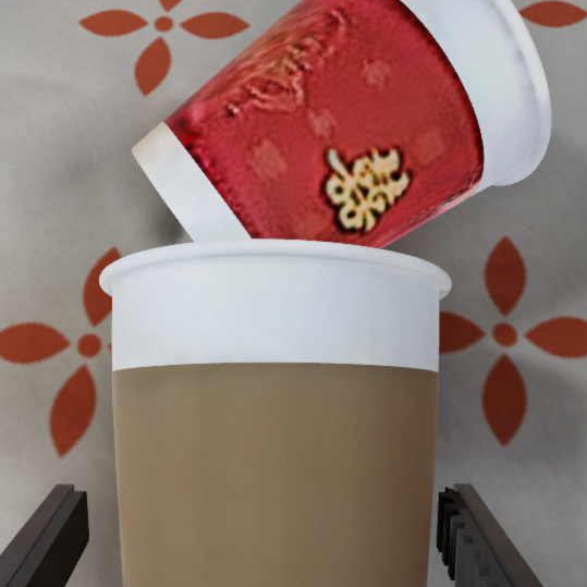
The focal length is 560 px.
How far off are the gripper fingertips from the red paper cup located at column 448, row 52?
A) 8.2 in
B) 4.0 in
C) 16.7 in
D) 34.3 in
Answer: B) 4.0 in
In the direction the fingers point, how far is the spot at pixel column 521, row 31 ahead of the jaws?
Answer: 0.4 in.
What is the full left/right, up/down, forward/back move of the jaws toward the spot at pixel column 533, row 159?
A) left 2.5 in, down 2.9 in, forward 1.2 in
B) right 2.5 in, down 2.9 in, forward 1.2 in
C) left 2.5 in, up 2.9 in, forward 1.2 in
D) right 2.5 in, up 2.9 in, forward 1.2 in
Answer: D) right 2.5 in, up 2.9 in, forward 1.2 in
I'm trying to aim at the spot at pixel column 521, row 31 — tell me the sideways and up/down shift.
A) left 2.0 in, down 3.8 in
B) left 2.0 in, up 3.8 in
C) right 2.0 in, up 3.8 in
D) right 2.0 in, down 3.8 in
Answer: C) right 2.0 in, up 3.8 in
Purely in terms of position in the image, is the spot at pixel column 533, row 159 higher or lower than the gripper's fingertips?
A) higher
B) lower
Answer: A) higher
